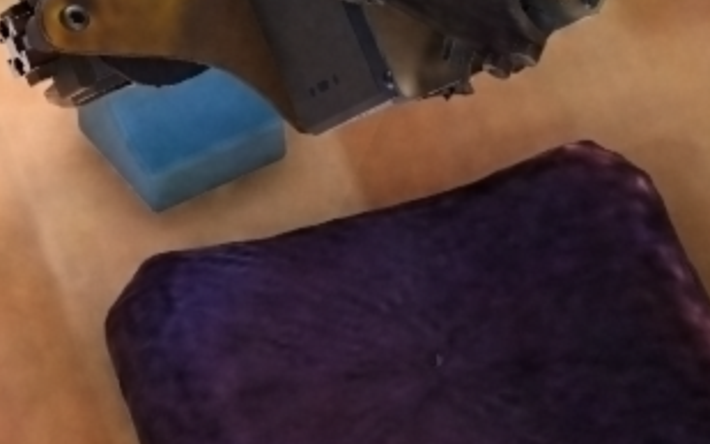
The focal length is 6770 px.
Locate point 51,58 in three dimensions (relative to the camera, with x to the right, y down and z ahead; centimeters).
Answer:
(-5.4, -2.9, 120.1)

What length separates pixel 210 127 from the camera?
127.2 centimetres

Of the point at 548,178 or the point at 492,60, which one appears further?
the point at 548,178

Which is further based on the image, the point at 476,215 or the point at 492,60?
the point at 476,215

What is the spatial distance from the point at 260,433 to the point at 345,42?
2.99 inches

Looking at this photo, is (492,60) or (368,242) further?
(368,242)

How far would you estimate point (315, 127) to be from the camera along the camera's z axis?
1192mm

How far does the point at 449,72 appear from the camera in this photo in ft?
3.815

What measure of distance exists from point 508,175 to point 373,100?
0.274 ft

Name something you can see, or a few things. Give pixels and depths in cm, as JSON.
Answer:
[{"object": "dark purple folded towel", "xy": [580, 355], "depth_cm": 120.4}]

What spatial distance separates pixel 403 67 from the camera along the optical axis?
45.67 inches

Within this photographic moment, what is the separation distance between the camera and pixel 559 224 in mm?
1231

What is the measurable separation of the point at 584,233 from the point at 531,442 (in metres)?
0.056

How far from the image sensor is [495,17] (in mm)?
1133

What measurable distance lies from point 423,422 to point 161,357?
0.052 metres

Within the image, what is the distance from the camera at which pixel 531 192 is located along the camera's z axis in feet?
4.062

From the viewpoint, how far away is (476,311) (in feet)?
3.985

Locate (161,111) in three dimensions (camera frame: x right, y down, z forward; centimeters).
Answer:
(-3.6, -2.1, 127.1)
